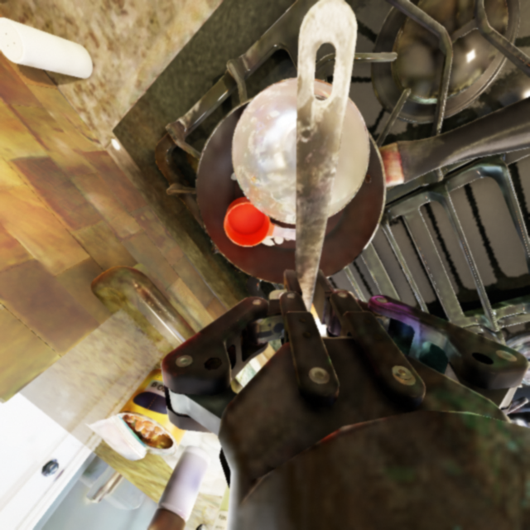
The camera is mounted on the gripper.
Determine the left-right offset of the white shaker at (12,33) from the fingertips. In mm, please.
Maybe 291 mm left.
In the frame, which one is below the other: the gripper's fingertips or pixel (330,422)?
In the frame, pixel (330,422) is below the gripper's fingertips.
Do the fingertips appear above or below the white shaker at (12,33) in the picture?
In the picture, the fingertips are below the white shaker at (12,33).
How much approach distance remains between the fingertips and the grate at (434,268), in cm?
It's 13.4 cm.
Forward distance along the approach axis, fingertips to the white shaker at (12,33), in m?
About 0.183 m along the axis.
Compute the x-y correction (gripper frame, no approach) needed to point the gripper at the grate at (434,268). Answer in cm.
Move the gripper 20.1 cm right and 4.4 cm down.
